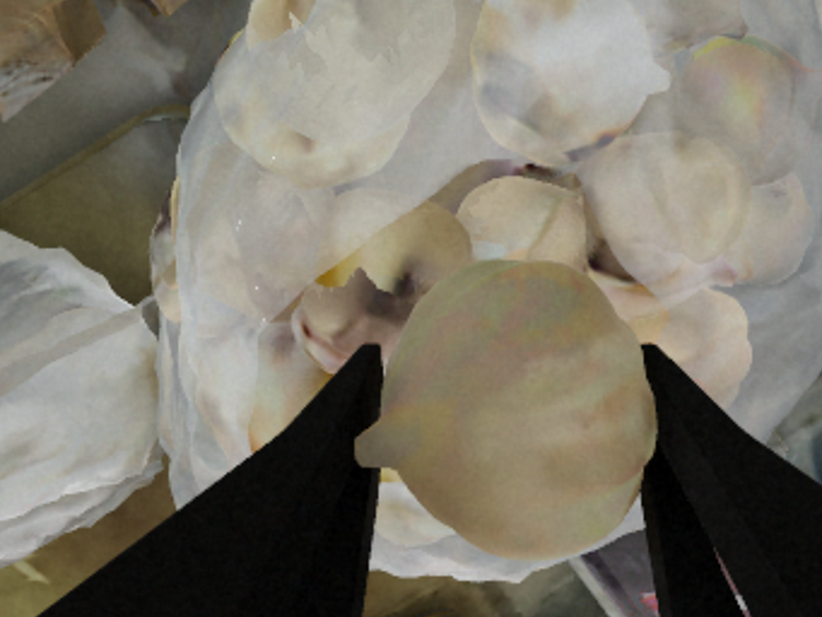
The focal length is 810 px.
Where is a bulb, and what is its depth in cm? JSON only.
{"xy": [271, 20], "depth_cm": 15.8}
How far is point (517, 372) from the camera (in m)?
0.109
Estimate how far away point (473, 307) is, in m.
0.115
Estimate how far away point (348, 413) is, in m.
0.110
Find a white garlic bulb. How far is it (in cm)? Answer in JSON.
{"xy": [548, 473], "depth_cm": 10.8}
